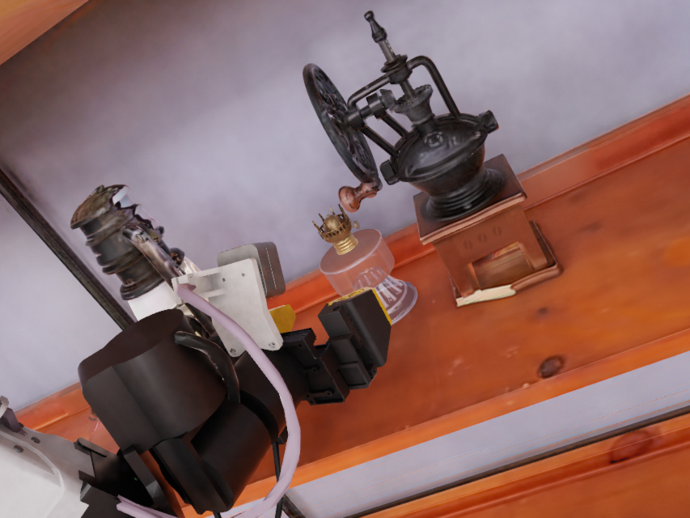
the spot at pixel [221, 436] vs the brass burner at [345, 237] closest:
The spot at pixel [221, 436].
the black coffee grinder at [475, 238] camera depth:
50 centimetres.
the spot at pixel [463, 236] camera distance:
50 centimetres.
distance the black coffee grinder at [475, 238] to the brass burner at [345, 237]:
12 centimetres.
